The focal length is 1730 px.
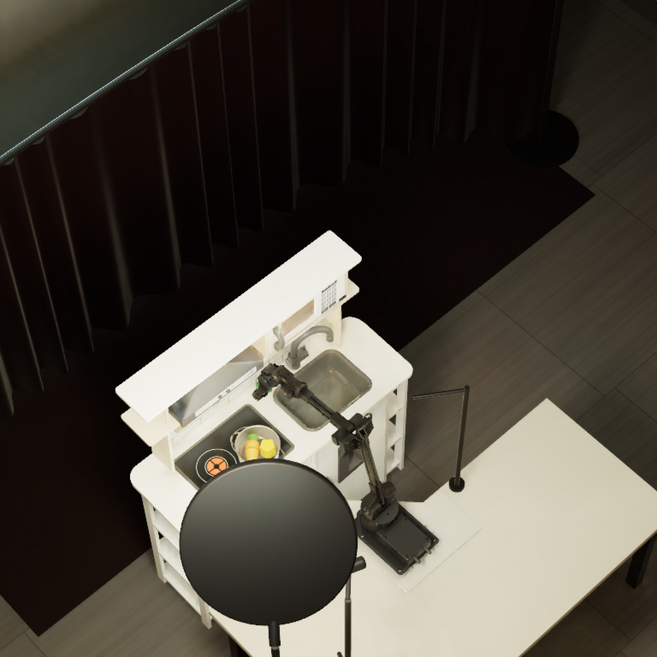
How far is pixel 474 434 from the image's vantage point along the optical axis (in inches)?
208.23

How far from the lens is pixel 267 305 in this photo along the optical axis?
4400mm

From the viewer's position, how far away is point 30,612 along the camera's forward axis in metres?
4.964

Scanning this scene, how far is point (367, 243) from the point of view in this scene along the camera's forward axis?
5697mm

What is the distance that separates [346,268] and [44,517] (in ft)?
4.355

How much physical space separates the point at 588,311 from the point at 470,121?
2.676ft

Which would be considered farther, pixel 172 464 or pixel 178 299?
pixel 178 299

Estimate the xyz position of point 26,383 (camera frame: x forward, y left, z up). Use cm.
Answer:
(534.2, 93.3, -17.1)

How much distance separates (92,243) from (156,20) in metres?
0.849

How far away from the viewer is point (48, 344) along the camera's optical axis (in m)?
5.291

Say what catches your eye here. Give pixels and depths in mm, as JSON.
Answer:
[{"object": "tap spout", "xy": [310, 333], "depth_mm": 4668}]

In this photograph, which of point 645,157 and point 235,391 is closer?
point 235,391

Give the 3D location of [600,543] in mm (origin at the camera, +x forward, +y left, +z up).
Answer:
(4593, -725, -572)

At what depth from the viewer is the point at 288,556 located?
3.517 m

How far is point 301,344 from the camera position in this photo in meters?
4.793

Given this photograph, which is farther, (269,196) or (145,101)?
(269,196)

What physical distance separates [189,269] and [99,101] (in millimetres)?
1000

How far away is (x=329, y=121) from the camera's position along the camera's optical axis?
5.560 metres
